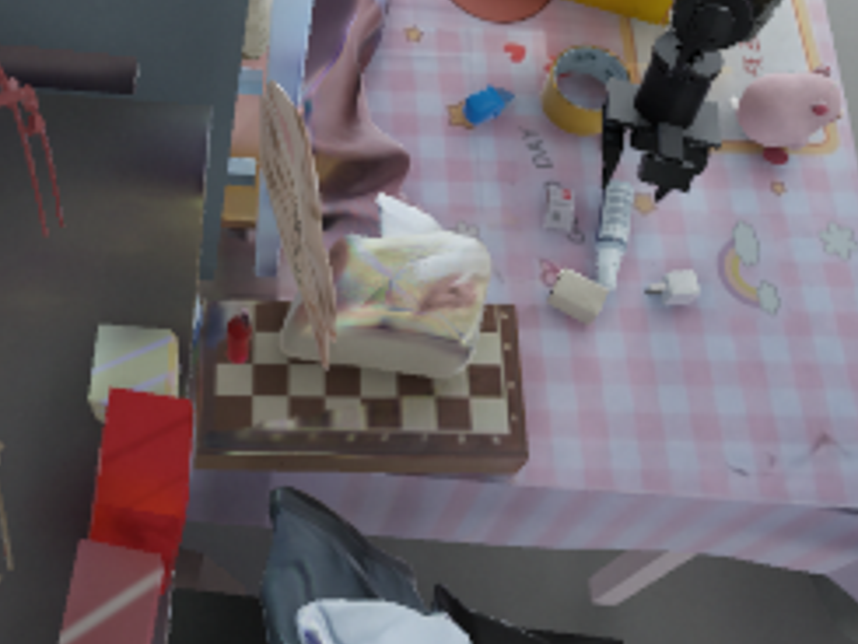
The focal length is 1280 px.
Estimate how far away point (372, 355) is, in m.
1.115
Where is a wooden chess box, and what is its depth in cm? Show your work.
Pixel: (271, 407)
Endpoints: (196, 385), (521, 390)
Span in the image = √((521 − 196)² + (390 − 385)²) = 325 px
True span ≈ 28.9 cm
Distance = focal length × true span / span in the image = 1280 × 28.9 / 325 = 113.8 cm
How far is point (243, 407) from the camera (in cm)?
112.5
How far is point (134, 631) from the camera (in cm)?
72.4
